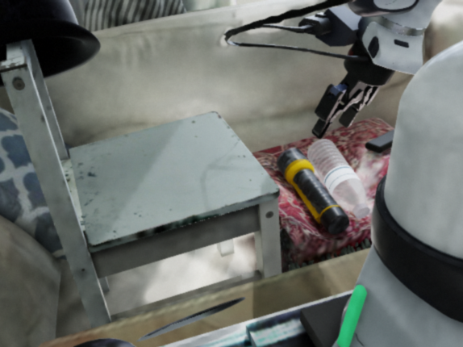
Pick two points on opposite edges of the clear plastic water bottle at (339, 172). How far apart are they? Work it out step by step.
Physical size ≈ 5.9 cm
Edges: (324, 183), (349, 166)
Apparent size = √((349 − 324)² + (183 − 166)²) = 30 px
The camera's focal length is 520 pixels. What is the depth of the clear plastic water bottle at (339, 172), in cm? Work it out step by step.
Depth = focal length × physical size ÷ apparent size = 520 × 5.9 ÷ 30 = 102.3 cm
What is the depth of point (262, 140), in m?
1.259
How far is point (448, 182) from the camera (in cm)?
27.9
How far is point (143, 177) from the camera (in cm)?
77.0
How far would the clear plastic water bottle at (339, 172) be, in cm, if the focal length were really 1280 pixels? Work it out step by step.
Depth = focal length × physical size ÷ apparent size = 1280 × 5.9 ÷ 30 = 251.7 cm
